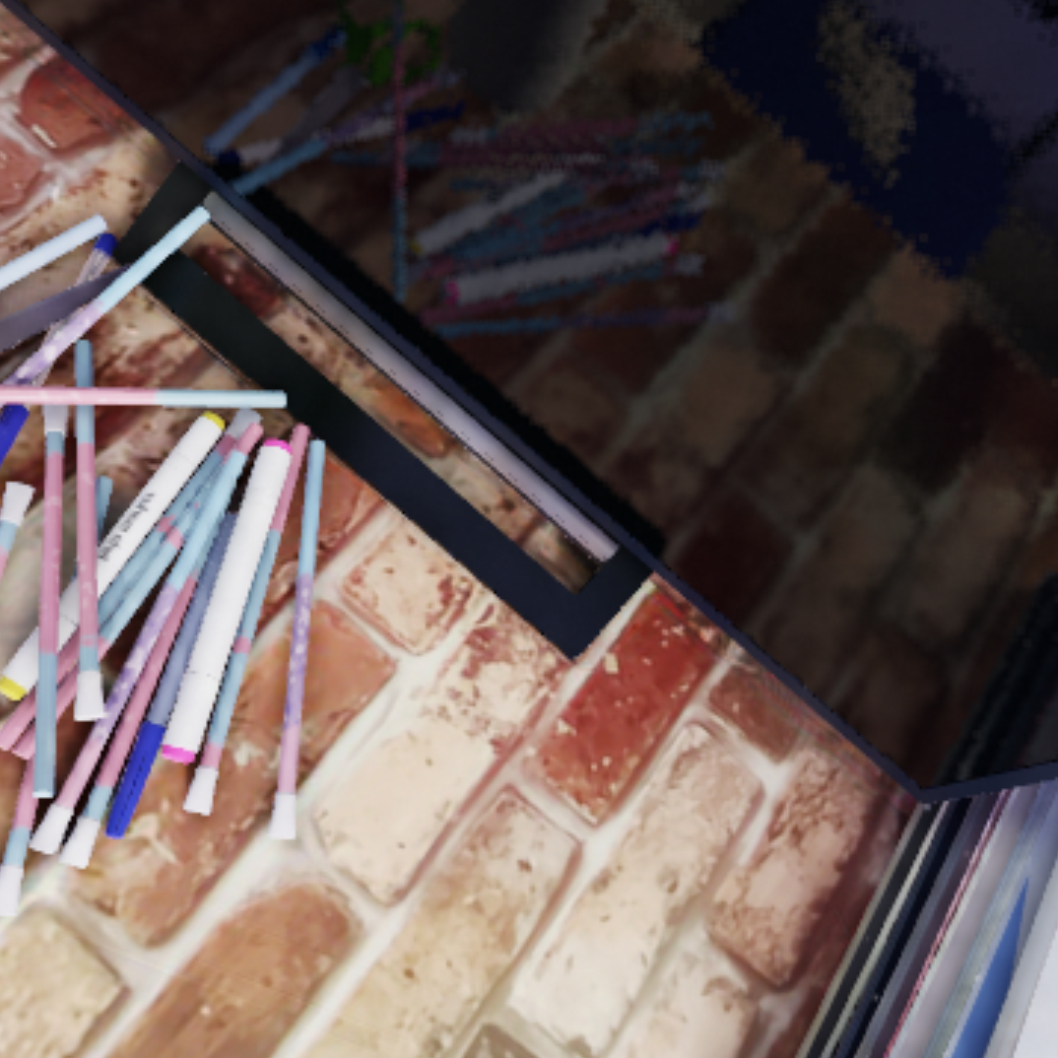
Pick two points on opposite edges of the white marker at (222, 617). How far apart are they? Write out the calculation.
Real size ≈ 15.0 cm
Endpoints: (174, 762), (281, 440)
Size in the image = √((281 - 174)² + (762 - 440)²) = 339 px
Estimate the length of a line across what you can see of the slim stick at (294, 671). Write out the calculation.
Real size ≈ 18.3 cm
Endpoints: (281, 838), (313, 441)
Size in the image = √((313 - 281)² + (838 - 441)²) = 398 px
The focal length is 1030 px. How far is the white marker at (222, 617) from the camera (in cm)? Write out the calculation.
Distance = focal length · real size / size in the image = 1030 · 15.0 / 339 = 45.6 cm
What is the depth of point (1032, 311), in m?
0.282
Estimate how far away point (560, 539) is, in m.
0.521
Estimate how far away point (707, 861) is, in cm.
49.1
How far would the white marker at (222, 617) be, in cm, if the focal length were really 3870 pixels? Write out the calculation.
Distance = focal length · real size / size in the image = 3870 · 15.0 / 339 = 171.2 cm
